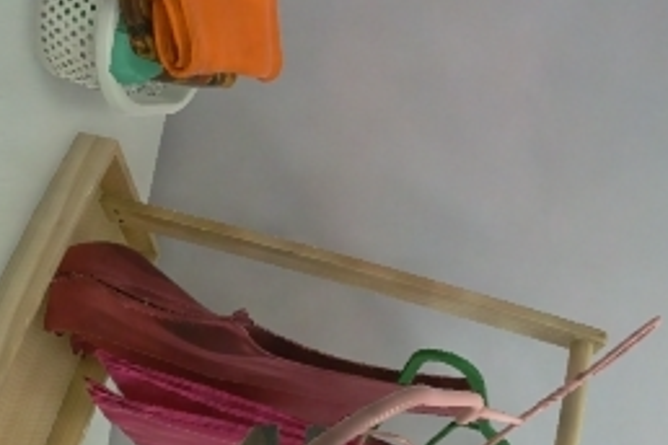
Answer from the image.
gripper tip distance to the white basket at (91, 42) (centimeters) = 43.6
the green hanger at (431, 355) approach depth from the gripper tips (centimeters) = 18.9
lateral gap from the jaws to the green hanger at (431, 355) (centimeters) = 9.4 right
